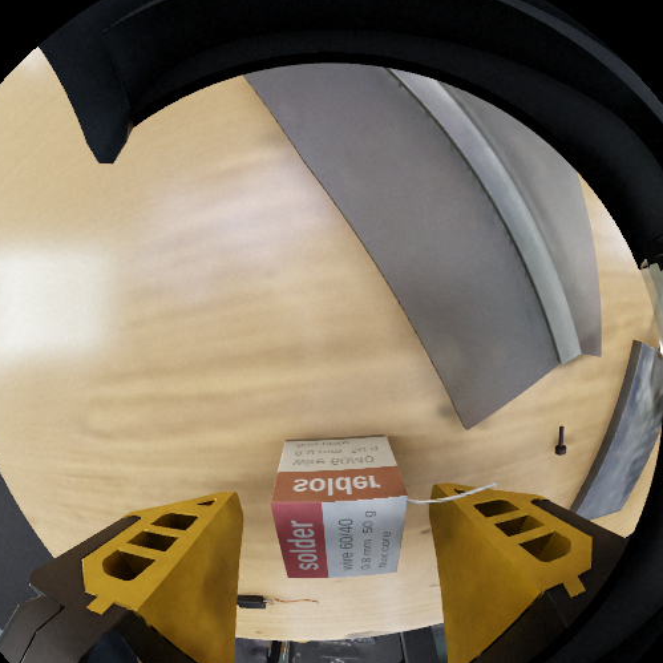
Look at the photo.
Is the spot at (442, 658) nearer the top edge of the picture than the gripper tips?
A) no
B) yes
A
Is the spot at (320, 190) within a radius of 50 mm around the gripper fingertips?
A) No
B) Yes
A
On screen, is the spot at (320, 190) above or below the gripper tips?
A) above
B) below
A
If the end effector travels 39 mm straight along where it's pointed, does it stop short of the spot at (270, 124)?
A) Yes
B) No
B
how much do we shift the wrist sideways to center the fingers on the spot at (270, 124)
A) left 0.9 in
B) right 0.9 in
A
